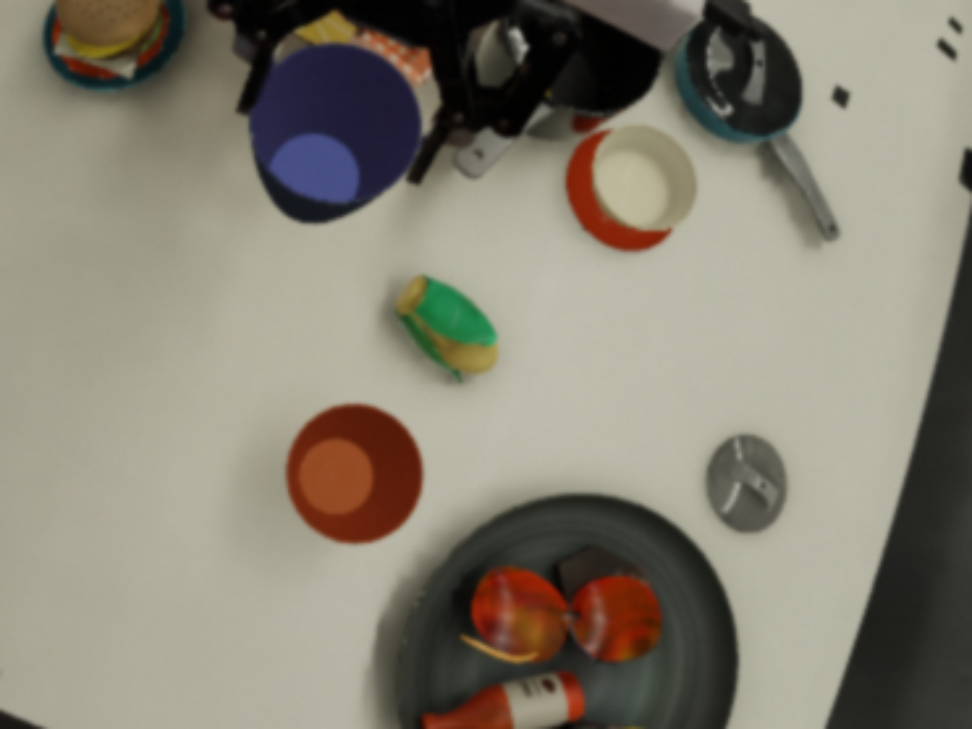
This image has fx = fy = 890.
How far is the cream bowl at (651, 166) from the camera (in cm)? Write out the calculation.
True size ≈ 7.8 cm
Edge pixels: (644, 125), (644, 230)
Size in the image = 230 - 125 = 105 px
Distance from the camera = focal length · true size / size in the image = 890 · 7.8 / 105 = 66.1 cm
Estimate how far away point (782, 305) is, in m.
0.70
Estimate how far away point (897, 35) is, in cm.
77.0
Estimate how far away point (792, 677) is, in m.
0.70
